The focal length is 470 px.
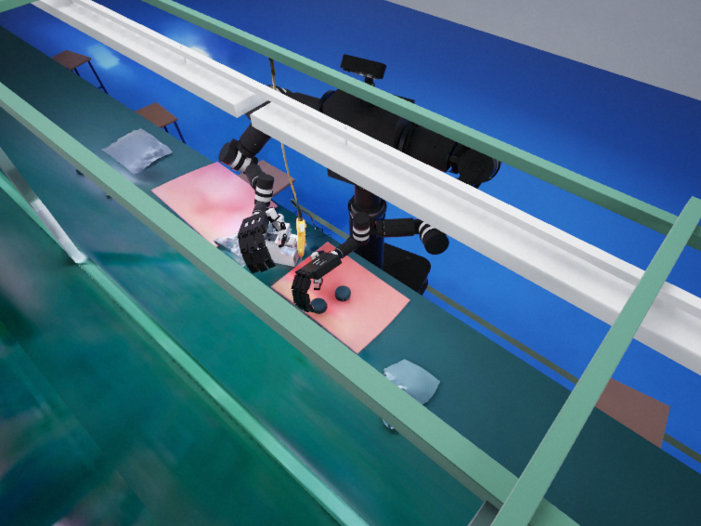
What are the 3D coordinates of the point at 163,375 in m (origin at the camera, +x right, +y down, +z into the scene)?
(-0.723, 0.437, 1.812)

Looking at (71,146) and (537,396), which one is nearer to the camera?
(71,146)

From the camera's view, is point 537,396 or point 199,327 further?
point 199,327

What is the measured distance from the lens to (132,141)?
2.695 m

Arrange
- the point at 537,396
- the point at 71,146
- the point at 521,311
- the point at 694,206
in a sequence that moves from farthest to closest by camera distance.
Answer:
1. the point at 521,311
2. the point at 537,396
3. the point at 71,146
4. the point at 694,206

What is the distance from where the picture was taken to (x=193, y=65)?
135.1 centimetres

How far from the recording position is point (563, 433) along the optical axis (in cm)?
57.7

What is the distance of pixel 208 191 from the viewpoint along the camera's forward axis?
8.179 feet

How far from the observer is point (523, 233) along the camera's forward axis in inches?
35.34

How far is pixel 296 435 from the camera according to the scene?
165.3 centimetres

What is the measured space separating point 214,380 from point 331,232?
5.867ft

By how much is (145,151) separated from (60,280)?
35.58 inches

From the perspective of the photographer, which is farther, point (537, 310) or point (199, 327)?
point (537, 310)

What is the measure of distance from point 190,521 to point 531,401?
1.233 meters

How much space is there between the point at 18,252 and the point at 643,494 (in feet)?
9.069

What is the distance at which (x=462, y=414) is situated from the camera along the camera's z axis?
169.2 centimetres

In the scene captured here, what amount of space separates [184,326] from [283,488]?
31.09 inches

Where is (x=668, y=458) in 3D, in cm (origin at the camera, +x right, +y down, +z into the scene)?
(107.1, 65.9, 157.9)

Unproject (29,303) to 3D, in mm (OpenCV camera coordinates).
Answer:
(-1407, 177, 2048)

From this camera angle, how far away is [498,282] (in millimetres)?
3081

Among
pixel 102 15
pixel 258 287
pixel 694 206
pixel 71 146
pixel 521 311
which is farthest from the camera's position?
pixel 521 311

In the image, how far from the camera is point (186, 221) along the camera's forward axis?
2.354 m

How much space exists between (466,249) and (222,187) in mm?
1707
